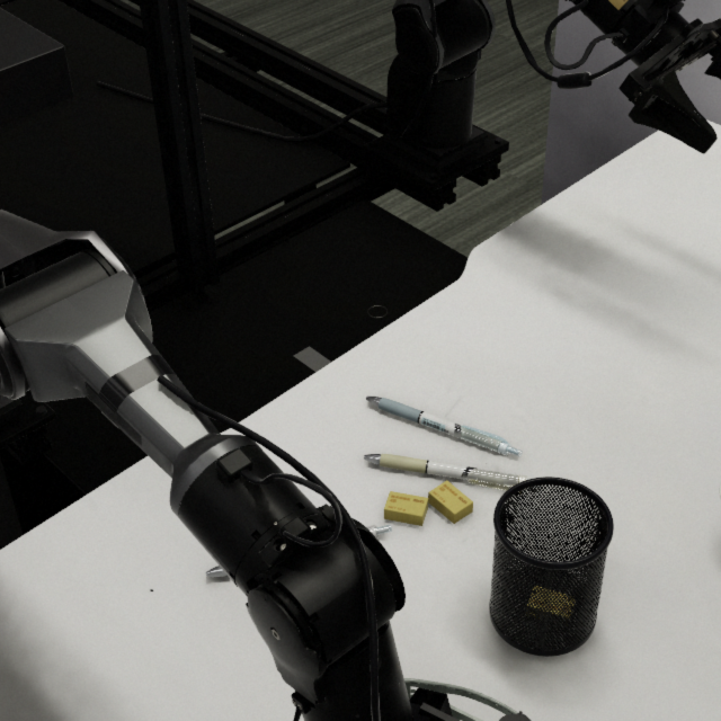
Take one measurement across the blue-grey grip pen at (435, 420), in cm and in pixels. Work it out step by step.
Actual span ≈ 14.9 cm
Edge pixels: (367, 396), (522, 452)
Span in pixels = sqrt((522 - 367)^2 + (452 - 396)^2) = 165 px
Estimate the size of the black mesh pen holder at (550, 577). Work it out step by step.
Actual span ≈ 12.9 cm
Edge pixels: (528, 653), (562, 478)
Span in pixels = sqrt((562 - 528)^2 + (653 - 478)^2) = 178 px
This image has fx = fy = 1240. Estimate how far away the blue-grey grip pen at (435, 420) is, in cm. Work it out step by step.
Distance from the camera = focal length * actual span / span in pixels = 1240 * 14.9 / 165 = 112.0 cm
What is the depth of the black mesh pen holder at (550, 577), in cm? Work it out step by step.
Distance from the camera = focal length * actual span / span in pixels = 1240 * 12.9 / 178 = 89.9 cm
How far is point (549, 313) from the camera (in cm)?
120.7
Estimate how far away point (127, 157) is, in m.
1.448
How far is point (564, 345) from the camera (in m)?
1.171
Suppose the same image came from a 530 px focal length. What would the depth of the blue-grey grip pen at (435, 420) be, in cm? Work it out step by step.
Distance from the camera = focal length * actual span / span in pixels = 530 * 14.9 / 165 = 47.9 cm
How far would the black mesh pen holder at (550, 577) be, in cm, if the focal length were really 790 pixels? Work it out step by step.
Distance from the camera = focal length * actual span / span in pixels = 790 * 12.9 / 178 = 57.3 cm
